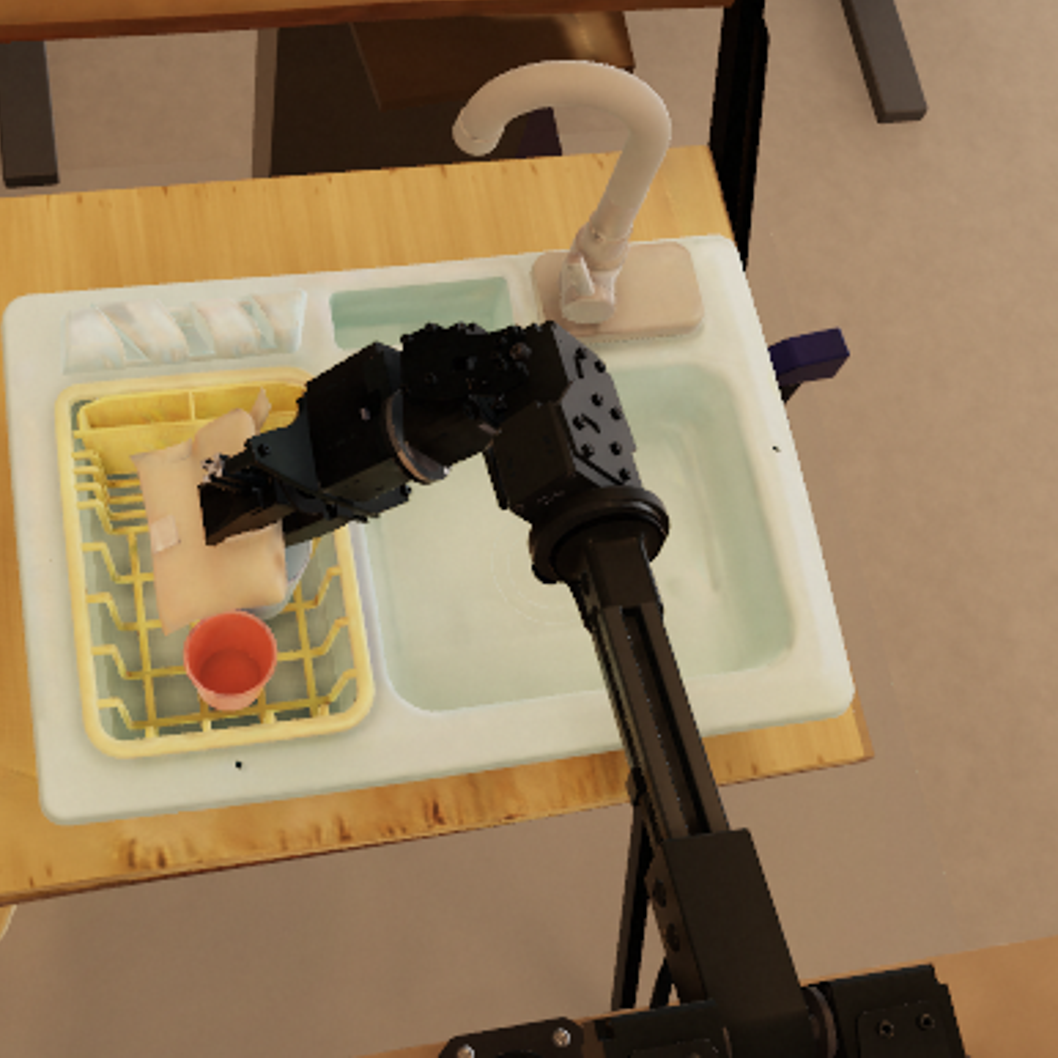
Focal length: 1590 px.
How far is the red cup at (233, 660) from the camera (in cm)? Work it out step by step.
Real size ~ 4.3 cm
Edge pixels: (183, 660), (276, 660)
Size in the image = 276 - 183 = 93 px
Distance = focal length * real size / size in the image = 1590 * 4.3 / 93 = 73.5 cm
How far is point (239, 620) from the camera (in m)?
0.75
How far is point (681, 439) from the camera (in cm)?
87.5
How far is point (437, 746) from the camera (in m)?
0.74
